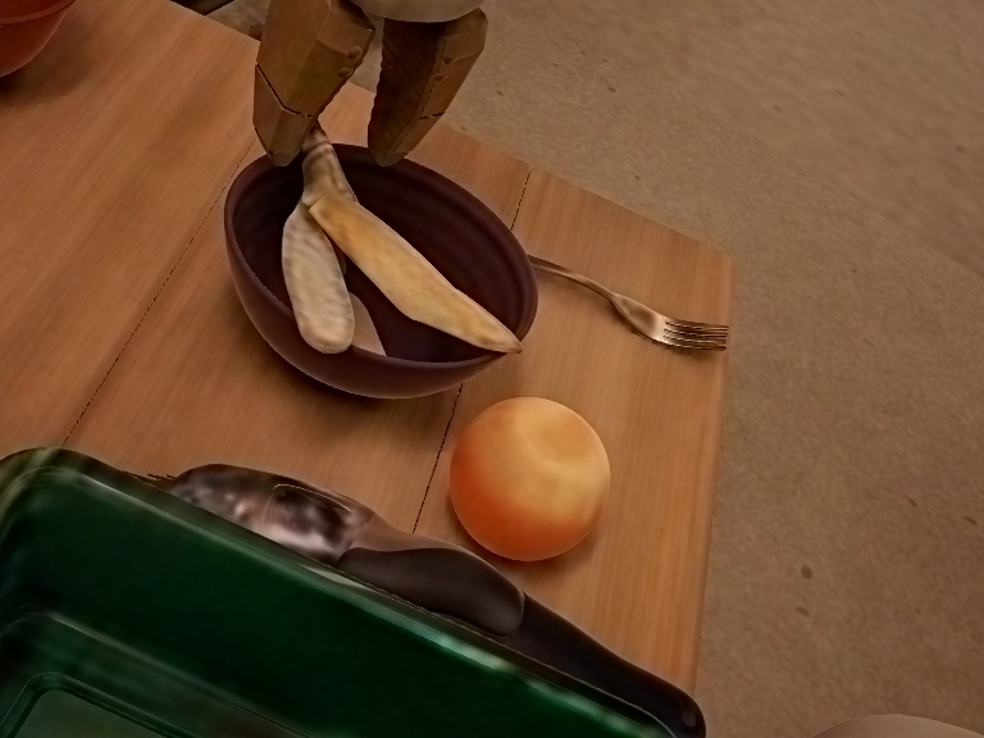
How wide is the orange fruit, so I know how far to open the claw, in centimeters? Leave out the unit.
7.1

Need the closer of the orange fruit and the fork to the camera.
orange fruit

